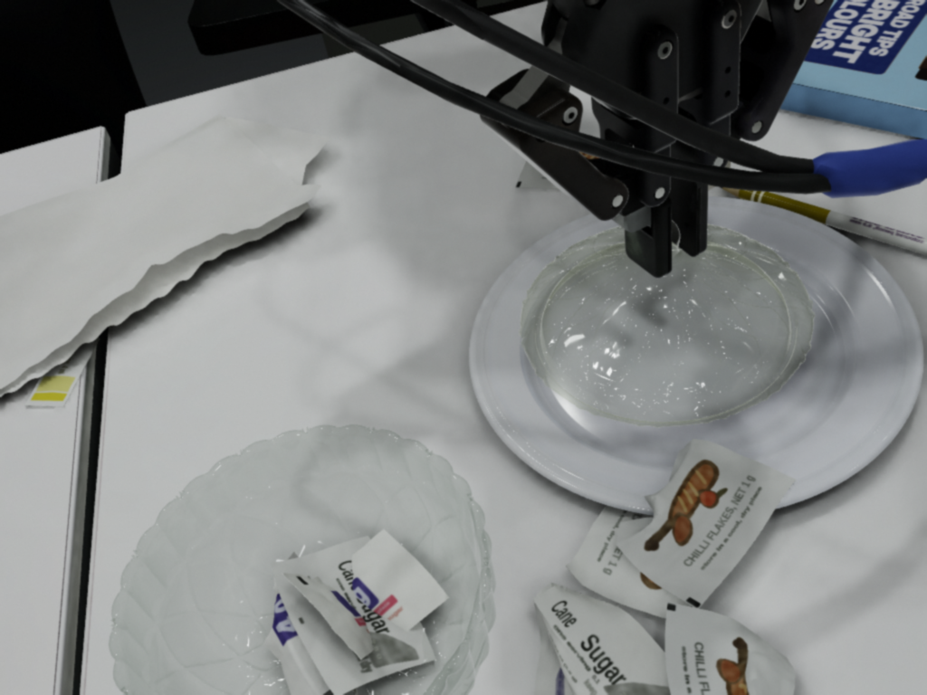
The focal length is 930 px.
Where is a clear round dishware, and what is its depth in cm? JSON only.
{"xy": [640, 355], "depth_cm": 36.8}
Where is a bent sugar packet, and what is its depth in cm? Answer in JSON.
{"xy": [377, 582], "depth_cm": 33.7}
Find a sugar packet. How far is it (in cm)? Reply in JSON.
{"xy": [607, 649], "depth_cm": 30.6}
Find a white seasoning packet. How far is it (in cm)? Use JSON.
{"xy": [691, 510], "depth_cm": 33.7}
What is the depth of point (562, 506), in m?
0.37
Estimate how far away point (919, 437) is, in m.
0.36
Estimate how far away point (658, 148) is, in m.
0.31
